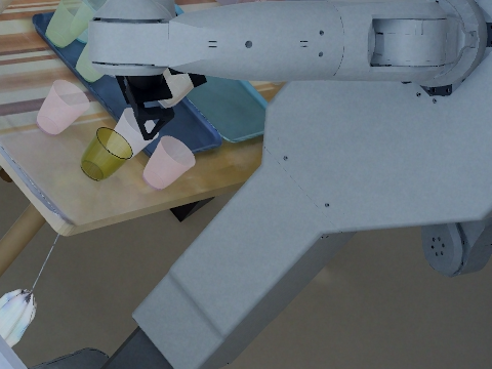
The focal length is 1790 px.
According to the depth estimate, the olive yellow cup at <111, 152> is 3.02 meters from the camera.
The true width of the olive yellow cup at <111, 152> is 0.06 meters.
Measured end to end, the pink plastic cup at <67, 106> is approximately 0.09 meters.
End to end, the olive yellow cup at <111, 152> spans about 0.09 meters.
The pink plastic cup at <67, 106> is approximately 0.06 meters in width.
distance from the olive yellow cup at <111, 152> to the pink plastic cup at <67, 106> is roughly 0.12 meters
